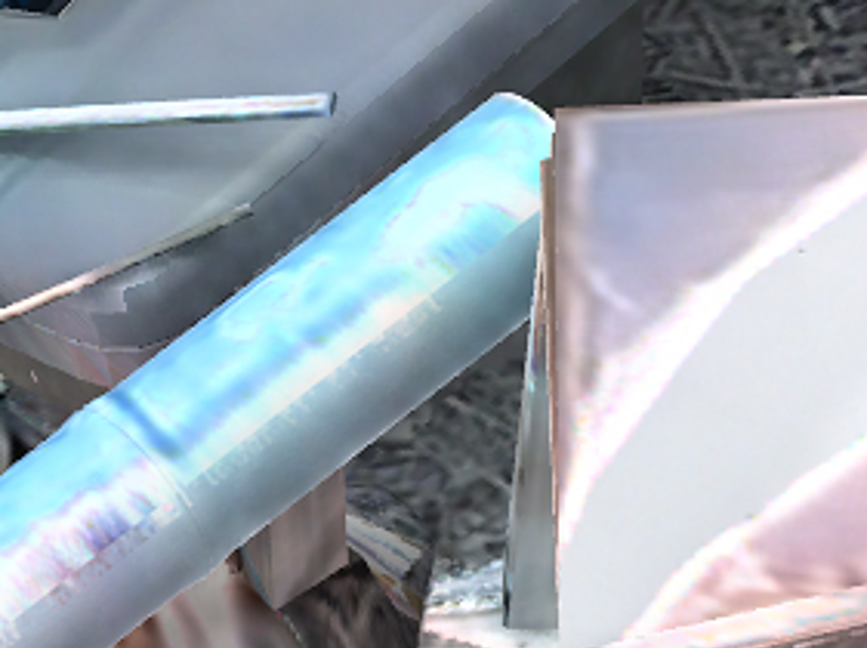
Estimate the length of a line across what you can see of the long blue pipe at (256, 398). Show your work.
True size ~ 7.3 cm
Edge pixels: (197, 321), (320, 481)
Apparent size = sqrt((320 - 197)**2 + (481 - 321)**2) = 202 px
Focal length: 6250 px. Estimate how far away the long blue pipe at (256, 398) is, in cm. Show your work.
Depth = focal length * true size / apparent size = 6250 * 7.3 / 202 = 225.9 cm
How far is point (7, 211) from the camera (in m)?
2.35
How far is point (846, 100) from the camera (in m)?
2.22
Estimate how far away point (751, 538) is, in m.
2.08
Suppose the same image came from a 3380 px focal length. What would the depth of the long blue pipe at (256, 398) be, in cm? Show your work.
Depth = focal length * true size / apparent size = 3380 * 7.3 / 202 = 122.1 cm
